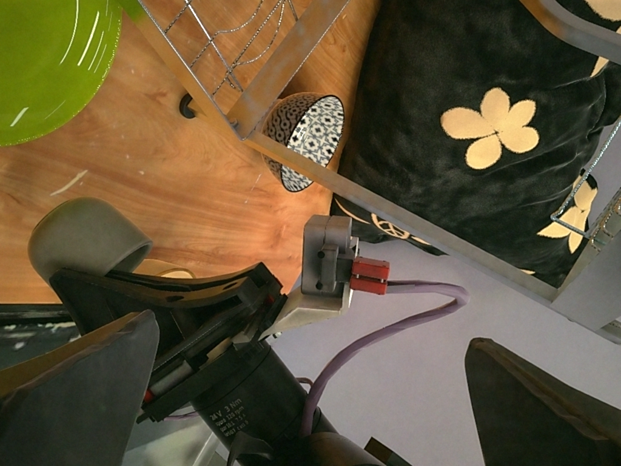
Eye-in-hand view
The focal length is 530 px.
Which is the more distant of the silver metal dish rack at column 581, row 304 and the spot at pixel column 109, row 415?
The silver metal dish rack at column 581, row 304 is the more distant one.
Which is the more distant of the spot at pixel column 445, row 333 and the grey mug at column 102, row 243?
The spot at pixel column 445, row 333 is the more distant one.
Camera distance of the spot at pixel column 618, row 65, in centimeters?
The camera is 68.5 centimeters from the spot at pixel column 618, row 65.
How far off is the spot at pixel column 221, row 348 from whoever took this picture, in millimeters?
Somewhere near 313 millimeters.
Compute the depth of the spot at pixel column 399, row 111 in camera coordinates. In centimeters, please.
I'd say 64.4 centimeters.
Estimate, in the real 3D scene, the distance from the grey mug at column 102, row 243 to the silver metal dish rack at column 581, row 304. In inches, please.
About 11.1 inches.
